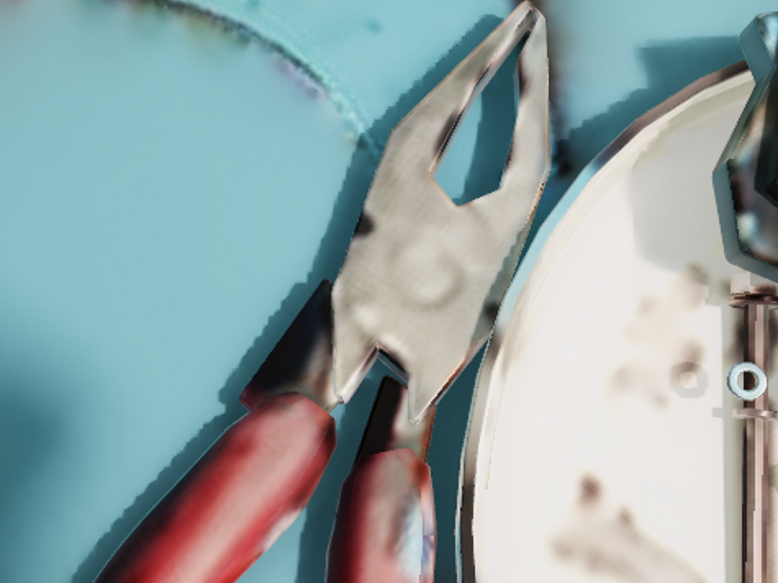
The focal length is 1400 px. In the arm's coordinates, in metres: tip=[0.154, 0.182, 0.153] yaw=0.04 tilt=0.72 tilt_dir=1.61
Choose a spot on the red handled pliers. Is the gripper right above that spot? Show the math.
Red handled pliers: at (428, 323)
Spot straight below the gripper: (362, 504)
Offset right in the picture ≈ 0.010 m
Offset up in the picture ≈ 0.030 m
Picture right, in the arm's axes = (cos(yaw), sin(yaw)) = (cos(0.04), sin(0.04)) = (0.999, 0.040)
Picture up, in the arm's axes = (-sin(yaw), cos(yaw)) = (-0.040, 0.999)
Move = offset right × picture right + offset up × picture up = 0.010 × (0.999, 0.040) + 0.030 × (-0.040, 0.999) = (0.009, 0.030) m
Goal = tip + move = (0.154, 0.182) + (0.009, 0.030) = (0.163, 0.212) m
Distance to move = √(0.009² + 0.030²) = 0.031 m
Lined up (within 0.02 m)? 0.031 ≥ 0.02, so no
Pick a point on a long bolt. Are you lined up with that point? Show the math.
Long bolt: at (749, 293)
Spot straight below the gripper: (362, 504)
Offset right in the picture ≈ 0.065 m
Offset up in the picture ≈ 0.035 m
Picture right, in the arm's axes = (cos(yaw), sin(yaw)) = (cos(0.04), sin(0.04)) = (0.999, 0.040)
Picture up, in the arm's axes = (-sin(yaw), cos(yaw)) = (-0.040, 0.999)
Move = offset right × picture right + offset up × picture up = 0.065 × (0.999, 0.040) + 0.035 × (-0.040, 0.999) = (0.064, 0.038) m
Goal = tip + move = (0.154, 0.182) + (0.064, 0.038) = (0.218, 0.220) m
Distance to move = √(0.064² + 0.038²) = 0.074 m
Lined up (within 0.02 m)? 0.074 ≥ 0.02, so no
